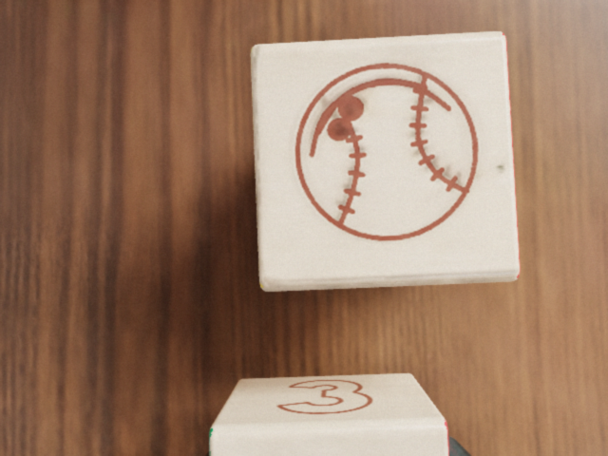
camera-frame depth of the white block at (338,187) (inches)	2.8
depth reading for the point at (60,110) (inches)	5.3
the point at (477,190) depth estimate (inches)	2.8
